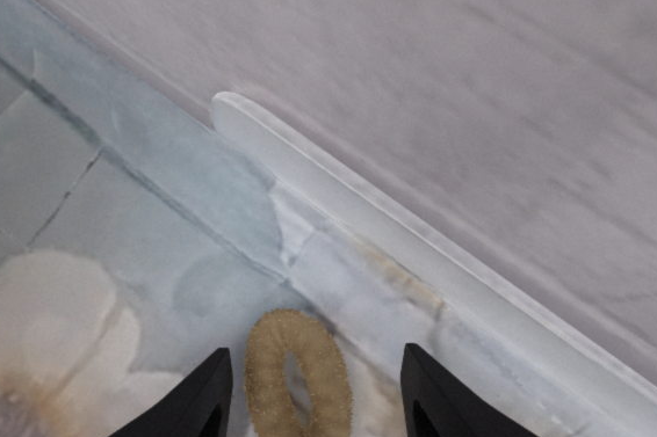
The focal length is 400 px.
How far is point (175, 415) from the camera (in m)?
0.08
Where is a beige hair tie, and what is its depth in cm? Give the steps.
Location: (265, 399)
Edge pixels: (246, 401), (348, 384)
Size in pixels = √((348 - 246)² + (401 - 384)²) = 103 px
Real size ≈ 3.0 cm
Depth = focal length × real size / size in pixels = 400 × 3.0 / 103 = 11.7 cm
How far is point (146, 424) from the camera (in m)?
0.07
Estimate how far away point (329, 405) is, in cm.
11.0
